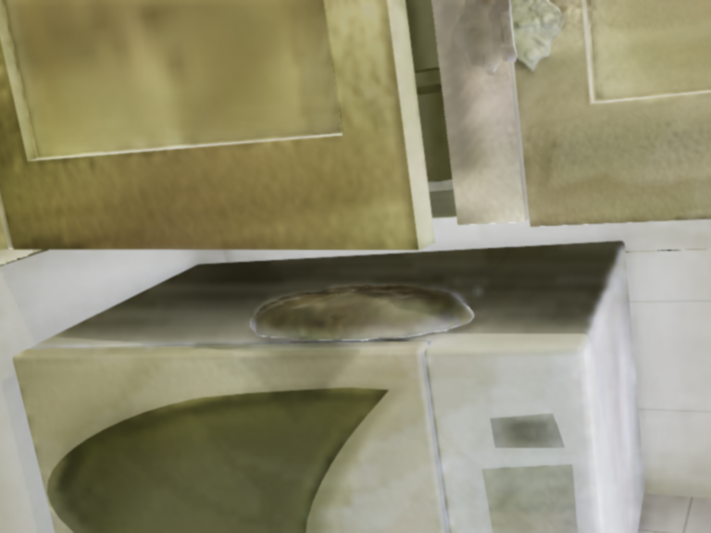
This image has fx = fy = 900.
**Question:** quick check: the surface at <557, 180> or the surface at <31, 292> closer to cam?
**Answer:** The surface at <557, 180>, it seems.

**Question:** What's the 3D distance the surface at <31, 292> to the surface at <19, 177>?
**Answer:** About 5.0 in, straight-line.

**Question:** What's the range from the camera to the surface at <341, 398>?
**Answer:** About 24.9 in.

**Question:** Distance from the surface at <117, 458> to the surface at <156, 62>?
**Answer:** It comes to 12.4 in.

**Question:** how far behind the surface at <156, 62>, depth-wise, is the surface at <117, 458>?
**Answer:** Estimated 4.3 in.

**Question:** How far do you reckon the surface at <221, 398> is from the surface at <341, 398>?
**Answer:** Roughly 3.8 in in a straight line.

**Question:** i need the depth for the surface at <221, 398>
**Answer:** About 26.4 in.

